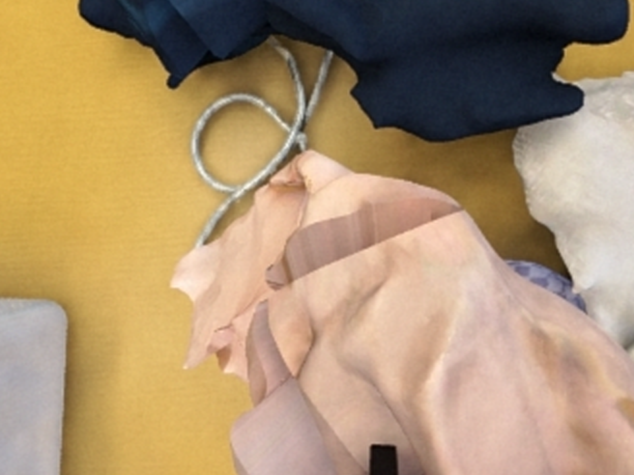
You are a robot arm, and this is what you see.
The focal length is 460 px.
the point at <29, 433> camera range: 0.395 meters.
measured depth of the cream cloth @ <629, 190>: 0.262 meters.
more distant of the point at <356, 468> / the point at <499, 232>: The point at <499, 232>.
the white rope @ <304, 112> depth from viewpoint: 0.379 meters.
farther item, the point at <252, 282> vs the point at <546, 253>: The point at <546, 253>.
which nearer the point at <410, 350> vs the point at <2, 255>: The point at <410, 350>.
